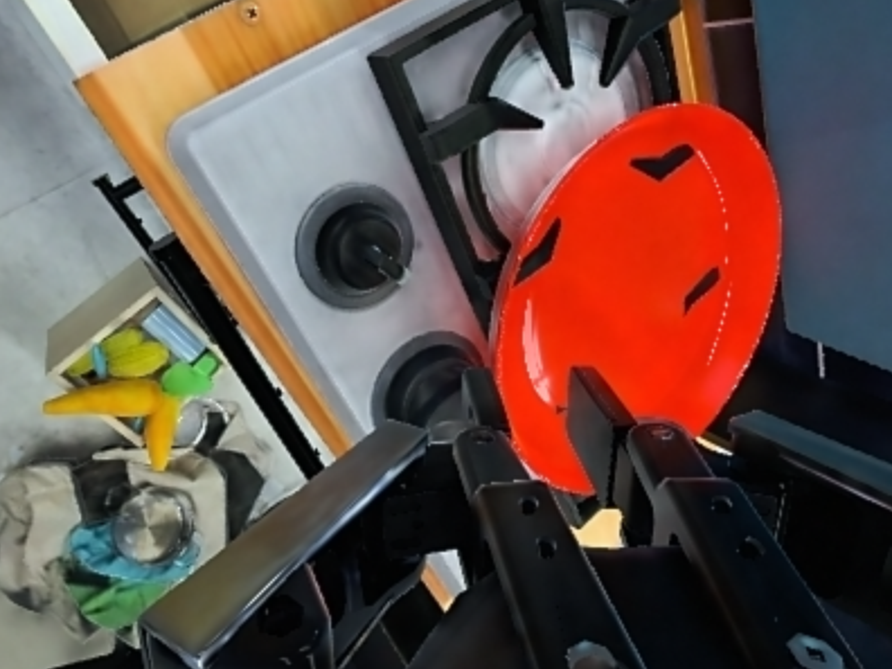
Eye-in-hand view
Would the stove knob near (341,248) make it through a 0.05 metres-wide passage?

Yes.

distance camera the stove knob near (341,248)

About 0.211 metres.

